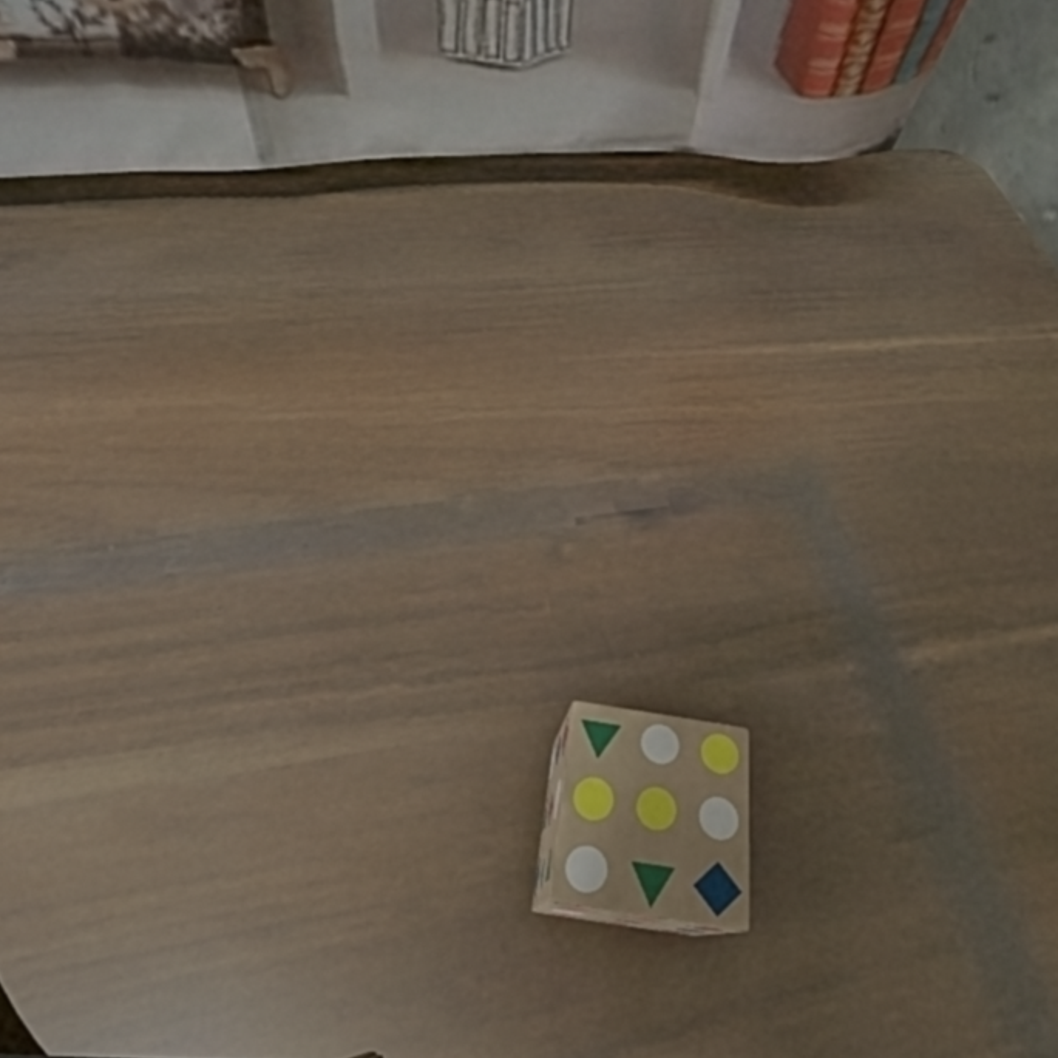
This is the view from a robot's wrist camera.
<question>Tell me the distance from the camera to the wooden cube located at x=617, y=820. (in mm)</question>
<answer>I'd say 214 mm.</answer>
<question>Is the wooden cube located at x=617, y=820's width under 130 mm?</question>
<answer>yes</answer>
